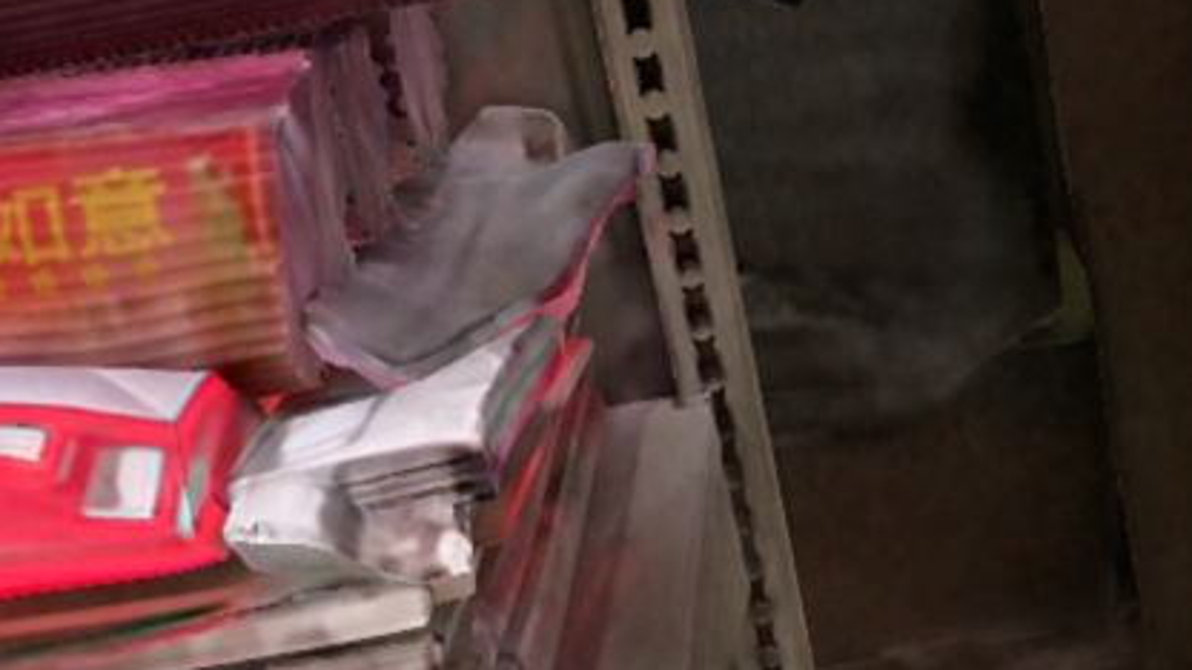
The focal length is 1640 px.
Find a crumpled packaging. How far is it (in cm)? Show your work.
Location: (445, 405)
Opposite edges: (307, 295), (542, 395)
Size in the image = sqrt((542 - 307)**2 + (395 - 295)**2) = 255 px
Actual size ~ 7.2 cm
Depth = focal length * actual size / size in the image = 1640 * 7.2 / 255 = 46.3 cm
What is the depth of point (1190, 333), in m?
1.440
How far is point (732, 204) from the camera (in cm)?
142.5
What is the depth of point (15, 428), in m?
0.427
